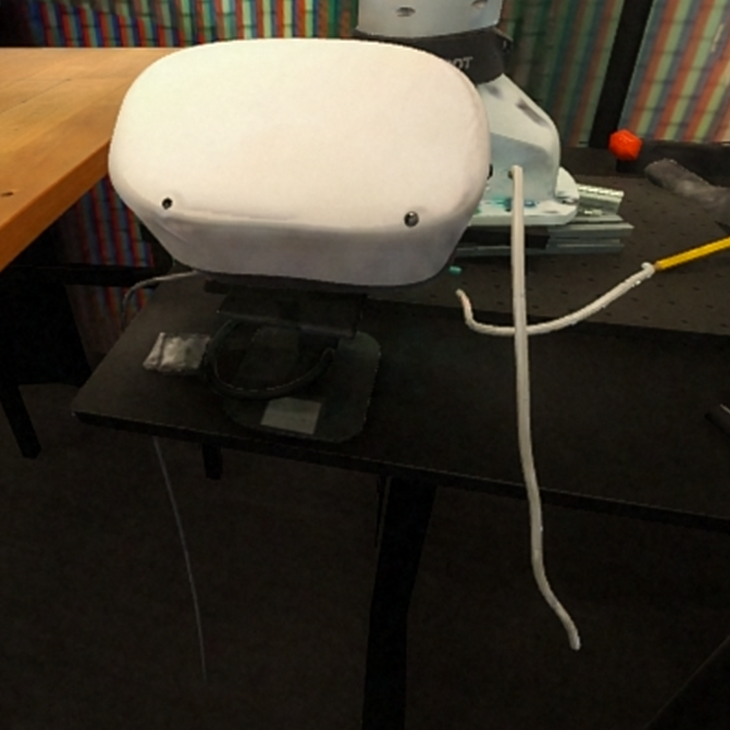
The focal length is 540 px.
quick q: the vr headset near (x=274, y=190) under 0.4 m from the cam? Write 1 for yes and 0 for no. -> 1
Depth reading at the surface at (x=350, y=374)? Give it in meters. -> ~0.381 m
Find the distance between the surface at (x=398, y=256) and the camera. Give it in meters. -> ~0.232 m
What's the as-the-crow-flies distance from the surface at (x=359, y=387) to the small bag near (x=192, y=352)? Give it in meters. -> ~0.122 m
